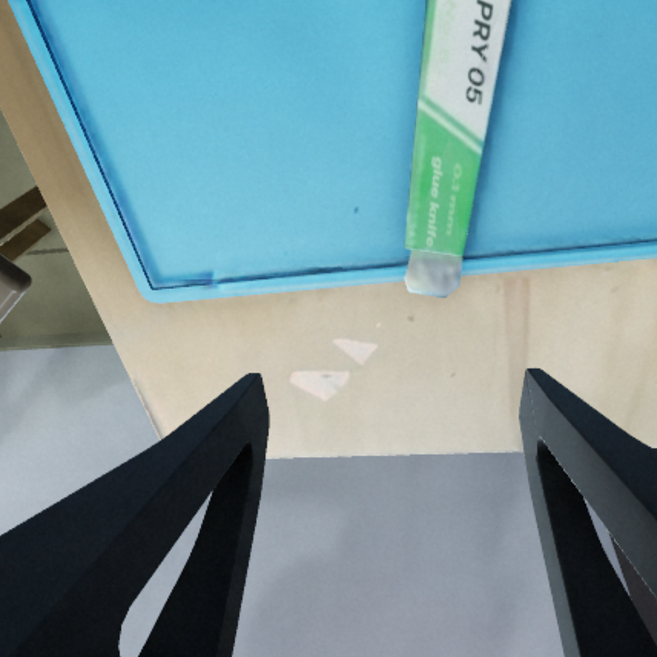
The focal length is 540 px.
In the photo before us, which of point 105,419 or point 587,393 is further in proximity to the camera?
point 105,419

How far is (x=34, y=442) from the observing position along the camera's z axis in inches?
42.45

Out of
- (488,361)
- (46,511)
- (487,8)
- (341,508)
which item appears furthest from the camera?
(341,508)

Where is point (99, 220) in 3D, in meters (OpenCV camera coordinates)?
(-0.083, -0.040, 0.202)

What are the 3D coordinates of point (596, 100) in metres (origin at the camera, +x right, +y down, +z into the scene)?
(0.080, -0.068, 0.154)

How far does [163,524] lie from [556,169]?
155mm

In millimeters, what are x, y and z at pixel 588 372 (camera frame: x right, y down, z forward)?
(108, 18, 215)

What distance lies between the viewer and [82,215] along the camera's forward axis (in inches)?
7.94

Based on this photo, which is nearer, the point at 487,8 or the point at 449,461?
the point at 487,8

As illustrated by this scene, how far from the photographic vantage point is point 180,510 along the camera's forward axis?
77 millimetres

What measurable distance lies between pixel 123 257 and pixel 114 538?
0.543ft

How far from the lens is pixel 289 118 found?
0.169 meters

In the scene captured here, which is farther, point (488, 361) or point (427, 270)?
point (488, 361)

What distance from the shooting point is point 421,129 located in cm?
16.0

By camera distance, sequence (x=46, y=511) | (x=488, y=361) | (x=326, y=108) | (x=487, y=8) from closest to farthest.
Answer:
1. (x=46, y=511)
2. (x=487, y=8)
3. (x=326, y=108)
4. (x=488, y=361)

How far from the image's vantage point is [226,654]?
96mm

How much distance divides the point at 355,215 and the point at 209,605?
12.9 centimetres

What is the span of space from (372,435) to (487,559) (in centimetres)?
57.7

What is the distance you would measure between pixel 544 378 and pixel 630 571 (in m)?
0.702

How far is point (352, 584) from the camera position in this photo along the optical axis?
2.404ft

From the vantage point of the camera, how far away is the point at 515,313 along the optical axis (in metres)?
0.203

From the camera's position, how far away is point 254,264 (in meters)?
0.203

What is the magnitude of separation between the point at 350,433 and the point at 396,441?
2.2 cm
